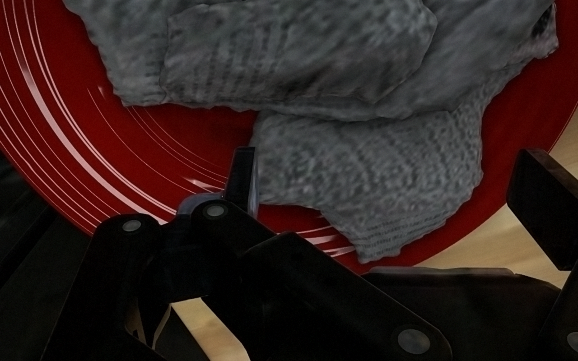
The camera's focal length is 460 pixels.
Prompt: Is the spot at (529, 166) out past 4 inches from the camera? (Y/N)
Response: Y

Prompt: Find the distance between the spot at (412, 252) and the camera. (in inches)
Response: It's roughly 9.2 inches from the lens.

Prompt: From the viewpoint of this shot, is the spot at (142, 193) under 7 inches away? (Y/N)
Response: N

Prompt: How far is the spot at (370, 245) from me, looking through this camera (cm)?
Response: Somewhere near 21.5 centimeters.

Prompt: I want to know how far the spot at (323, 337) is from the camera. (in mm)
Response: Looks like 80 millimeters.

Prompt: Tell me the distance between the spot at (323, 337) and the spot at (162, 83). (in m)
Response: About 0.126 meters, straight-line.

